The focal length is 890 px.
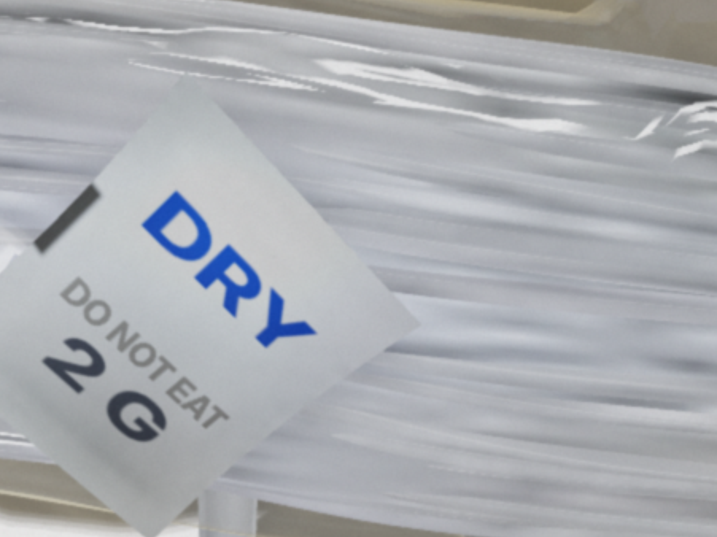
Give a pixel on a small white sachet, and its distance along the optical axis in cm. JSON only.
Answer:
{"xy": [204, 320], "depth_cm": 10.0}

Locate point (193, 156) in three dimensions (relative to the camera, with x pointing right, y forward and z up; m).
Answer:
(-0.018, 0.096, 0.012)

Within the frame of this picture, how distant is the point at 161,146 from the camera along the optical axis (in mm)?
95

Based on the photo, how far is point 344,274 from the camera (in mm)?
104

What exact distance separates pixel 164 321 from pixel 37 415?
2.1 centimetres

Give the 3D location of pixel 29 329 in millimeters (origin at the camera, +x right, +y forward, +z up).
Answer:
(-37, 98, -7)

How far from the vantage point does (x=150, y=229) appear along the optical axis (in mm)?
96

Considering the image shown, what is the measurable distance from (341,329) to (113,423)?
2.9 cm

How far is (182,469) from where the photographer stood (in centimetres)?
10.7

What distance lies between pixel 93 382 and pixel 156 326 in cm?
1.1

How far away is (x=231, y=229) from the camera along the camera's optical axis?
0.099m

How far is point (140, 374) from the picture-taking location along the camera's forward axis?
3.99 inches

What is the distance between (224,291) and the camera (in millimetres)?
100

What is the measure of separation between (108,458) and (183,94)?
0.045 m

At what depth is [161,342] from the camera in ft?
0.329
